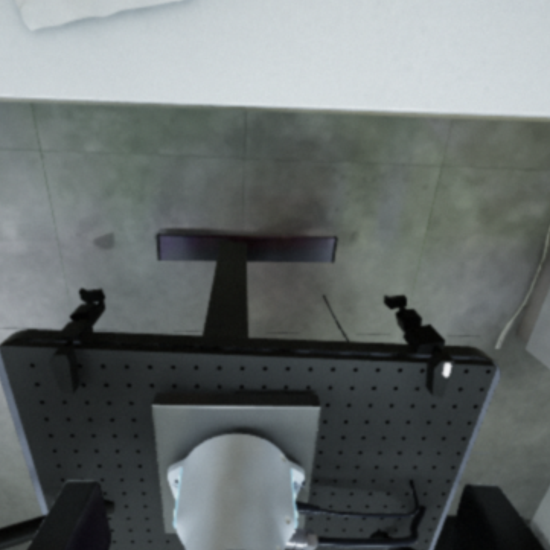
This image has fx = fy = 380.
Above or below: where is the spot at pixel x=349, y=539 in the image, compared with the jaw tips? In the image, the spot at pixel x=349, y=539 is below the jaw tips.
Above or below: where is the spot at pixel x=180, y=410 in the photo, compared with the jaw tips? The spot at pixel x=180, y=410 appears above the jaw tips in the photo.
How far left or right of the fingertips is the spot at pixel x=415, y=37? It's 11.1 cm right.
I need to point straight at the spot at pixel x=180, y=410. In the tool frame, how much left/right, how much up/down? Shift 10.0 cm left and 23.7 cm down.
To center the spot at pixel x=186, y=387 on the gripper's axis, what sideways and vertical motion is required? Go 9.5 cm left and 22.0 cm down.
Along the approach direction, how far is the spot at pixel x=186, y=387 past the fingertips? 34.2 cm forward.
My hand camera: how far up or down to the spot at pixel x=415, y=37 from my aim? Approximately 15.3 cm up.
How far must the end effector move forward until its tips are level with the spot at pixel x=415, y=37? About 24.9 cm, forward only.
